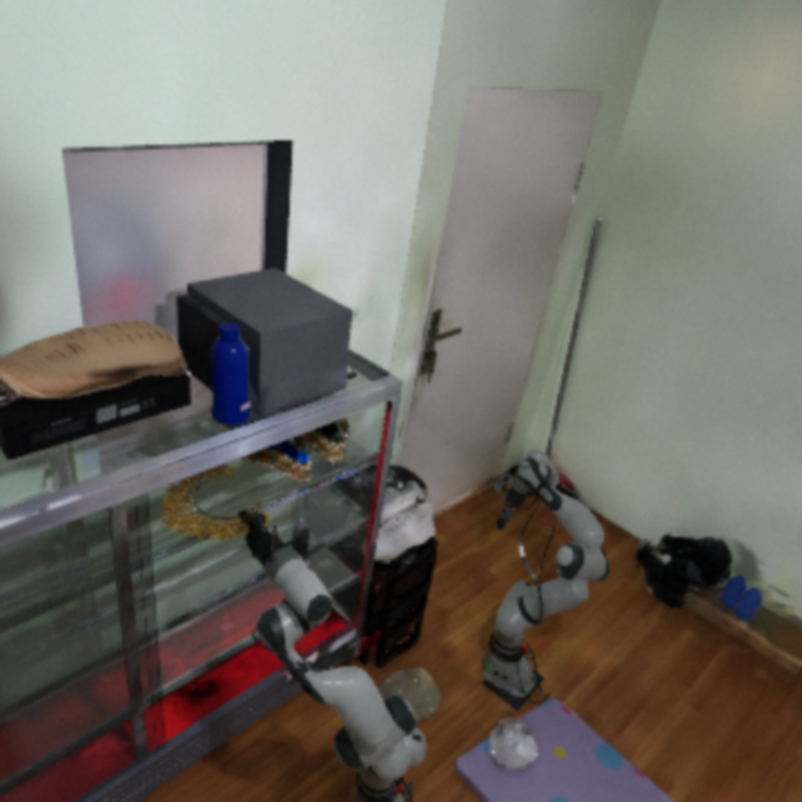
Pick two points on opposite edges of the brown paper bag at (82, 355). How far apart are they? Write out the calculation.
True size ≈ 15.2 cm
Edges: (77, 327), (90, 391)
Size in the image = √((90 − 77)² + (391 − 327)²) = 65 px
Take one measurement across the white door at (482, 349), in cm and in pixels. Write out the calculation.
True size ≈ 200.8 cm
Edges: (452, 505), (535, 89)
Size in the image = √((535 − 452)² + (505 − 89)²) = 424 px
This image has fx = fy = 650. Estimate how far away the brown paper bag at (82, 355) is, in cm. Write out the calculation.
Distance = focal length × true size ÷ size in the image = 650 × 15.2 ÷ 65 = 152.0 cm
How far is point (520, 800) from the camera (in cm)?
214.2
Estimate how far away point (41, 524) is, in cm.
129.7
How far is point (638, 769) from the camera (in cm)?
228.0
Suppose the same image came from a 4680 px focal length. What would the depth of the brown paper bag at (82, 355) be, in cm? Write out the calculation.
Distance = focal length × true size ÷ size in the image = 4680 × 15.2 ÷ 65 = 1094.4 cm
